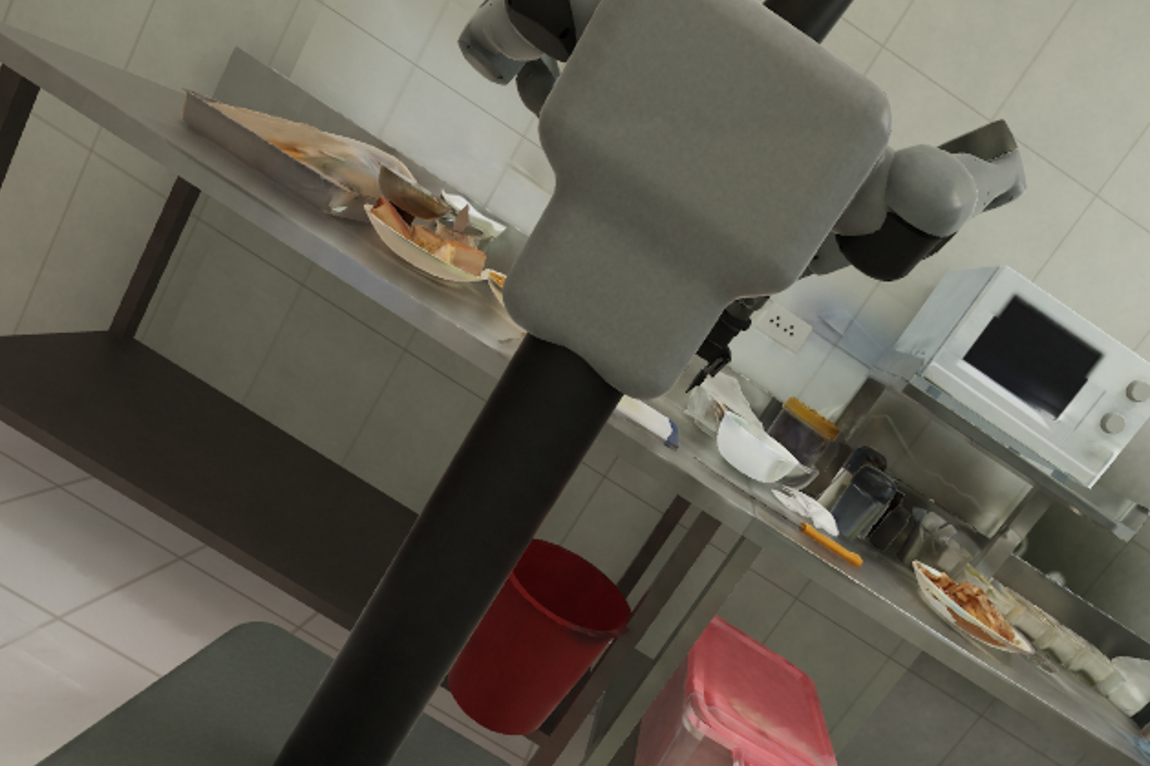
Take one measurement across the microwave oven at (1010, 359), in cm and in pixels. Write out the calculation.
True size: about 49.2 cm
Endpoints: (926, 301), (1129, 440)
Apparent size = sqrt((1129 - 926)^2 + (440 - 301)^2) = 246 px
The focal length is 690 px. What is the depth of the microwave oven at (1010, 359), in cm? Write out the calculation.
Depth = focal length * true size / apparent size = 690 * 49.2 / 246 = 138.0 cm
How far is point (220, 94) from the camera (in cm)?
162.7
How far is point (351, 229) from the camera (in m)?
1.319
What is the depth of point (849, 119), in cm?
63.5
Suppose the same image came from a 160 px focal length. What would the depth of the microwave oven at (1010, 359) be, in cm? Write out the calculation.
Depth = focal length * true size / apparent size = 160 * 49.2 / 246 = 32.0 cm
